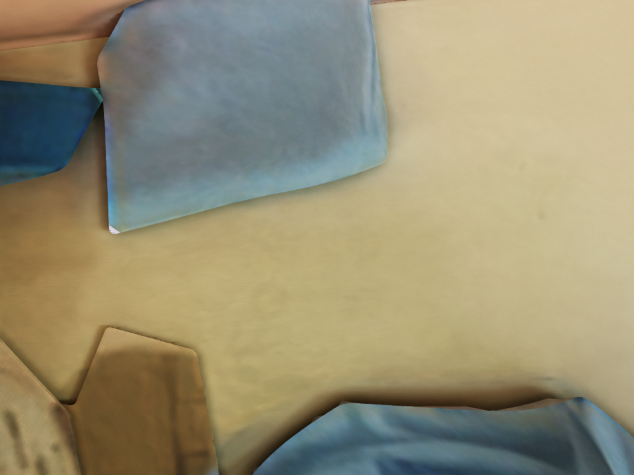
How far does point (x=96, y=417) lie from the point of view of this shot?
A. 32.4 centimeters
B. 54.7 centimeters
A.

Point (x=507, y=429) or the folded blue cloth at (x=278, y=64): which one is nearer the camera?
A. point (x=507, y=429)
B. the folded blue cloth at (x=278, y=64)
A.

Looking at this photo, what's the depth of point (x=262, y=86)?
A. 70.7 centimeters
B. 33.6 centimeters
B.

